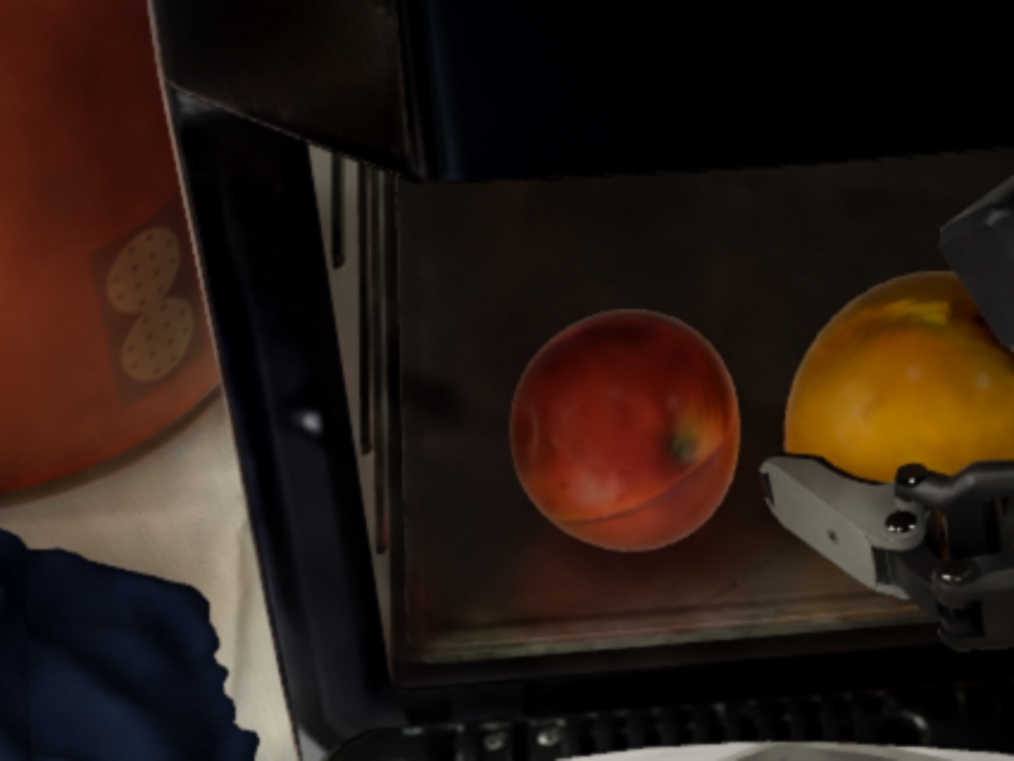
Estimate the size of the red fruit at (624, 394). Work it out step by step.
Real size ~ 6.4 cm
Edge pixels: (624, 309), (624, 551)
Apparent size = 551 - 309 = 242 px
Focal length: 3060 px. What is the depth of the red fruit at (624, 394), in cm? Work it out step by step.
Depth = focal length * real size / apparent size = 3060 * 6.4 / 242 = 80.9 cm
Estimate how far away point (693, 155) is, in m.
0.629
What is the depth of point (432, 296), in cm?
92.2
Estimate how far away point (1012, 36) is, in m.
0.613
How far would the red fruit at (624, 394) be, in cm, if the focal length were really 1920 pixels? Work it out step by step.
Depth = focal length * real size / apparent size = 1920 * 6.4 / 242 = 50.8 cm
